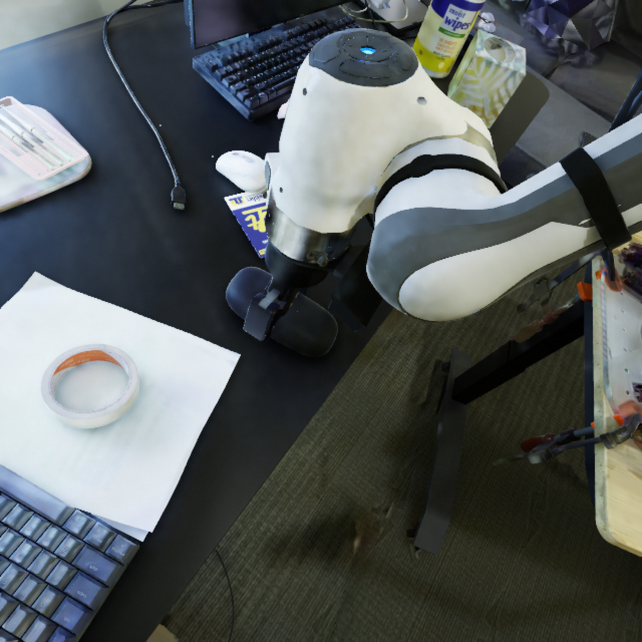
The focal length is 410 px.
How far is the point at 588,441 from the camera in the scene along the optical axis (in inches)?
23.15

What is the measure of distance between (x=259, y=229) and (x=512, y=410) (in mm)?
1215

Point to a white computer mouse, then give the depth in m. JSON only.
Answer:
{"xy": [244, 172], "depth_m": 0.654}

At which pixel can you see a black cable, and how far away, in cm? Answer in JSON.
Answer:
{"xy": [179, 194], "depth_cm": 62.9}

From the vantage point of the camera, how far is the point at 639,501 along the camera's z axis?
21.59 inches

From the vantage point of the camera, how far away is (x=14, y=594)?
34.9 centimetres

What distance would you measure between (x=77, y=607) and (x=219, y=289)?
375 mm

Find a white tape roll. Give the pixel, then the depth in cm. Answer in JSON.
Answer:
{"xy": [108, 354], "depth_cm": 47.9}

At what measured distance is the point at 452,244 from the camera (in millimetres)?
251

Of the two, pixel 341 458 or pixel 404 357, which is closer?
pixel 341 458

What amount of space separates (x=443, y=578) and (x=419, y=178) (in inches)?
47.89

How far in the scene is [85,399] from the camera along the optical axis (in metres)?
0.461

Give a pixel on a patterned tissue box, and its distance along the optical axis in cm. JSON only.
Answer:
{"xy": [469, 88], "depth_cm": 88.3}

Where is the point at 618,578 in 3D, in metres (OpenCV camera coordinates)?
(0.911, 0.788, 1.261)

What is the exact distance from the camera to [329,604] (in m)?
1.053

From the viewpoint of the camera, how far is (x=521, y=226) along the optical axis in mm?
238

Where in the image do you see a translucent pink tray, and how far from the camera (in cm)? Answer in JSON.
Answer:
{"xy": [44, 173], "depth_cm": 59.2}

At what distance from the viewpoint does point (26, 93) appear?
26.37 inches

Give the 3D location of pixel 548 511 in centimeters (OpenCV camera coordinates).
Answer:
(72.3, 60.5, 131.1)

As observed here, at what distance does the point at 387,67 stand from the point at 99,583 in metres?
0.475

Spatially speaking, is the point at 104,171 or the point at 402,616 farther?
the point at 402,616

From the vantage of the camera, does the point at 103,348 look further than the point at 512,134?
No
